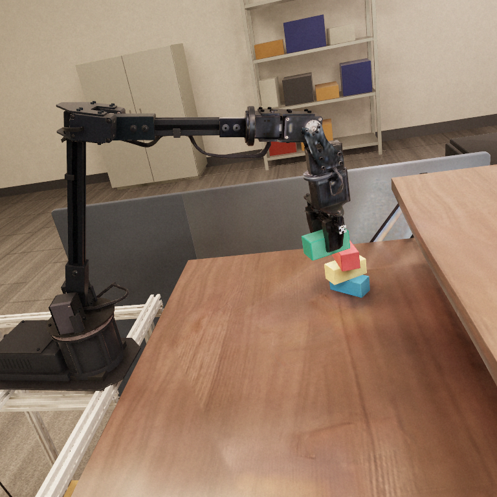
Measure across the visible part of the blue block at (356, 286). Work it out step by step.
Real size ≈ 5.2 cm
Opposite edges: (337, 291), (369, 284)
Size in pixels = √((369 - 337)² + (291 - 284)²) = 33 px
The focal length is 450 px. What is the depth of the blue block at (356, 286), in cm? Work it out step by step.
Depth = focal length × real size / size in pixels = 450 × 5.2 / 33 = 70.9 cm
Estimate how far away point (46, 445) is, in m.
1.108
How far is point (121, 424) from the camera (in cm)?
57.0
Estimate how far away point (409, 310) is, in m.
0.669
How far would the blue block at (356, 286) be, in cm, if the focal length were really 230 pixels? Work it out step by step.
Depth = focal length × real size / size in pixels = 230 × 5.2 / 33 = 36.2 cm
